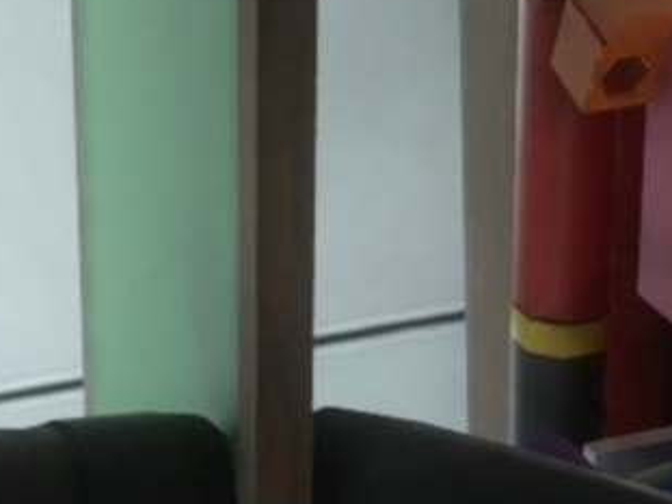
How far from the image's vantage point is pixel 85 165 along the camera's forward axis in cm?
30.9

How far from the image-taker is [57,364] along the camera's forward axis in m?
0.512

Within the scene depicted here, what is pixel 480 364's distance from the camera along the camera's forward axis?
0.463m

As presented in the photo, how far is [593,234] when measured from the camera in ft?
1.087

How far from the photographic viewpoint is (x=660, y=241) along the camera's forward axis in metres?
0.307

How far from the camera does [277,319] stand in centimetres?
19.0

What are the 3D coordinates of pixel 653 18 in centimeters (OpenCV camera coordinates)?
(4.6, -3.4, 28.4)

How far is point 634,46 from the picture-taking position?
29.1 cm

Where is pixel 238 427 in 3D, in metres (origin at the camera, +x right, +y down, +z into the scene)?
(-0.010, 0.018, 0.203)

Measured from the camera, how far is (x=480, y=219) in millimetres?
448

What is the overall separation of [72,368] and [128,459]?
324mm

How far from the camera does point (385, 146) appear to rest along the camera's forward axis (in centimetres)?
52.1

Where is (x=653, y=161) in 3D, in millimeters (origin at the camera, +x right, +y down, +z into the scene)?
(50, -14, 305)
